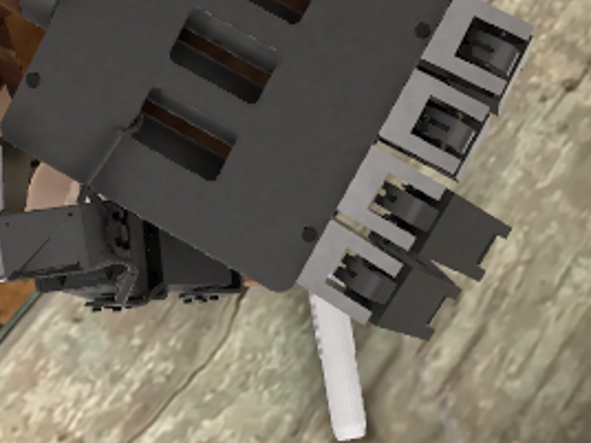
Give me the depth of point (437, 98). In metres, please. 0.343 metres
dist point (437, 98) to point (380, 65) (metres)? 0.022 metres
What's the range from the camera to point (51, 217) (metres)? 0.347 metres
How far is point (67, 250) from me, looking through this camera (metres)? 0.348 metres
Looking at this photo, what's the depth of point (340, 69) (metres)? 0.347 metres
